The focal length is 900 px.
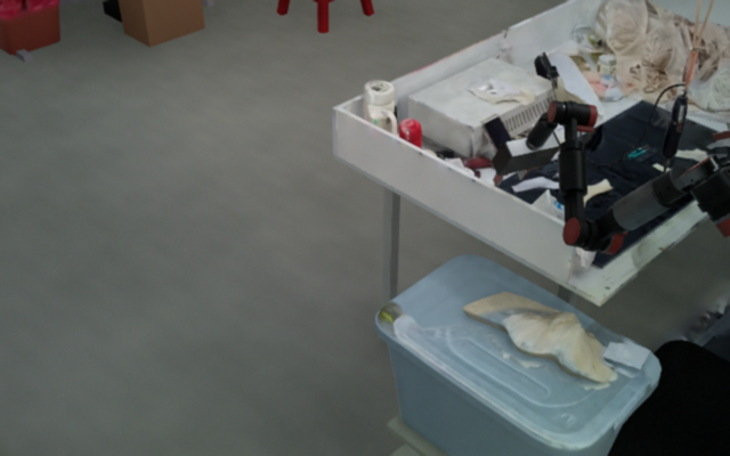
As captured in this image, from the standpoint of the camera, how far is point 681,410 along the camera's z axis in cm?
246.4

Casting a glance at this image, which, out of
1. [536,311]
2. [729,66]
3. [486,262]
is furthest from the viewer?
[729,66]

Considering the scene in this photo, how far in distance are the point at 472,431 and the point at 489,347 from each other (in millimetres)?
202

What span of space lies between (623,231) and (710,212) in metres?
0.219

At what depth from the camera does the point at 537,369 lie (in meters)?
2.062

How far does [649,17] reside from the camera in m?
3.042

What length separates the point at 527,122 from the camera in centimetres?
269.4

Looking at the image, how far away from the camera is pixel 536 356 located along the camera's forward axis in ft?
6.846

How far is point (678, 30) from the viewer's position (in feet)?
9.473

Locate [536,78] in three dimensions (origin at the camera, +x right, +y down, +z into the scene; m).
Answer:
(0.525, -0.459, 2.754)

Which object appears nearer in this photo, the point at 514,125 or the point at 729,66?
the point at 514,125

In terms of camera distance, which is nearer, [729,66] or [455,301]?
[455,301]

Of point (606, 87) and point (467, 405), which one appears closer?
point (467, 405)

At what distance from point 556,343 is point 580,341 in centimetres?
5.5

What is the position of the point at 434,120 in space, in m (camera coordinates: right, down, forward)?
(0.201, -0.314, 2.621)

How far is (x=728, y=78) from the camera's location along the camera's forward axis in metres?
2.833

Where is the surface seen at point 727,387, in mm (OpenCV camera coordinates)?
(1021, 449, 2536)

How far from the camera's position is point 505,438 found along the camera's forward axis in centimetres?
202.0

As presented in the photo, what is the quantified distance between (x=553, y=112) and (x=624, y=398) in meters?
0.657

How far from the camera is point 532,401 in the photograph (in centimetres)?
199.5

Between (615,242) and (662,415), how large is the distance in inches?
30.66

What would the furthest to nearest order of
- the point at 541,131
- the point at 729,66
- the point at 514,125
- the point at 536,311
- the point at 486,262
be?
the point at 729,66, the point at 514,125, the point at 486,262, the point at 536,311, the point at 541,131

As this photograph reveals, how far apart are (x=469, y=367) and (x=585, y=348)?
0.895 ft
